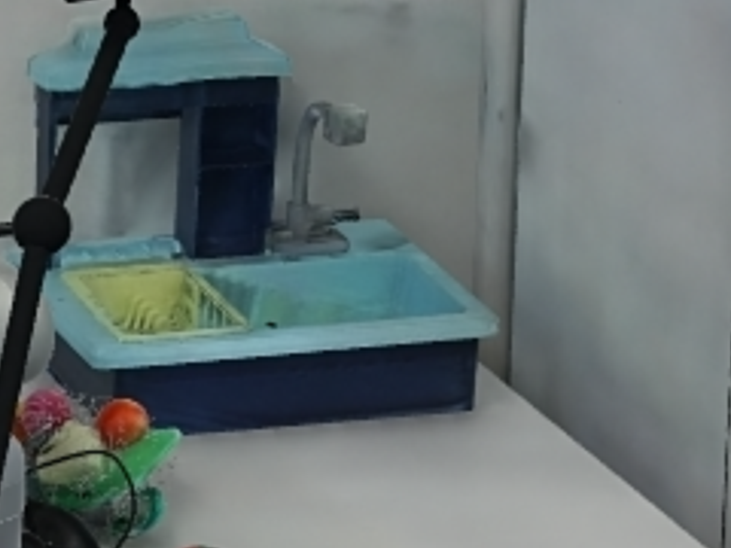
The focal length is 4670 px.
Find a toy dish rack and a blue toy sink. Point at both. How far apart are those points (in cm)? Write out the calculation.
Toy dish rack: at (123, 305), depth ≈ 445.2 cm
Blue toy sink: at (379, 324), depth ≈ 435.8 cm
Difference across the image ≈ 24.3 cm
Depth difference = 445.2 − 435.8 = 9.4 cm
Distance = √(difference across the image² + depth difference²) = √(24.3² + 9.4²) = 26.1 cm
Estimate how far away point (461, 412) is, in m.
4.450
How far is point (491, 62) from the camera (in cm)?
467.1
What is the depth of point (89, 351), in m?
4.262
